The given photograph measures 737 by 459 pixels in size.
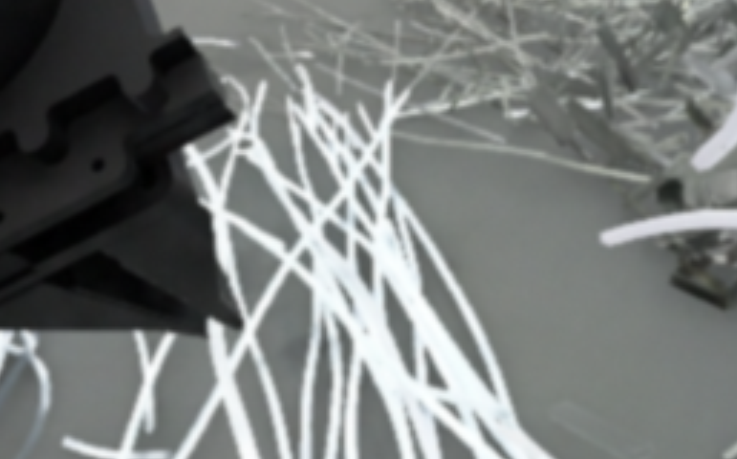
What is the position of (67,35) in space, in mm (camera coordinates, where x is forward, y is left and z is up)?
(106, 53, 33)

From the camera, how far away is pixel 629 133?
33.9 cm

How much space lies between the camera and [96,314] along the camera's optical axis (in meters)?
0.14

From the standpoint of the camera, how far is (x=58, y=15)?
0.11 metres

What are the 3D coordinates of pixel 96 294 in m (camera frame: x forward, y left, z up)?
(0.133, 0.060, -0.014)

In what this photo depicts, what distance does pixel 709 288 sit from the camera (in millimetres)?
292

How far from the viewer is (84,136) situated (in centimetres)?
10.6

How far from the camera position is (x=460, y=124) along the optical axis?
42.3 centimetres

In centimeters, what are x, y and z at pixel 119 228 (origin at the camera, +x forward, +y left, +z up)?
(11.4, 4.7, 0.0)

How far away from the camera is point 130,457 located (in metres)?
0.25

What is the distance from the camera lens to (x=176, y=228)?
4.81 inches

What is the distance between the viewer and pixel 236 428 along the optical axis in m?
0.15
